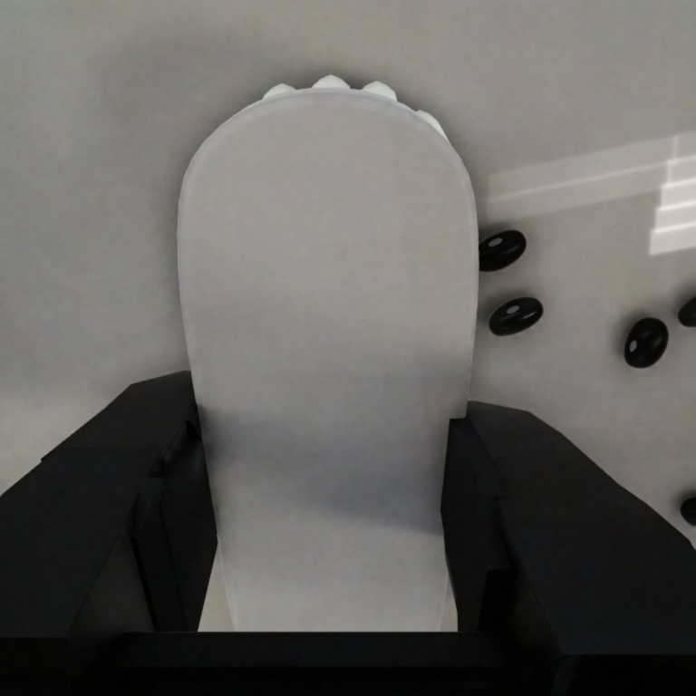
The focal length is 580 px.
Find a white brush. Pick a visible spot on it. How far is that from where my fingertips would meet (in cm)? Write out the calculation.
Where the fingertips would meet: pixel (333, 448), depth ≈ 8.6 cm
White brush: pixel (331, 269), depth ≈ 6.5 cm
Forward = object depth - fingertip depth = 6.5 - 8.6 = -2.1 cm
Right of the fingertips ≈ 0.0 cm
Down from the fingertips ≈ -2.4 cm
Straight-line distance = √(forward² + right² + down²) = √((-2.1)² + 0.0² + (-2.4)²) = 3.2 cm
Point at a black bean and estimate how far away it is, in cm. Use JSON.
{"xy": [509, 242], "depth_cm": 8.7}
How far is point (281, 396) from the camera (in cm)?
7.4
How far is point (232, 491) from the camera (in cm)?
8.1
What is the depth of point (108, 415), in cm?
7.1
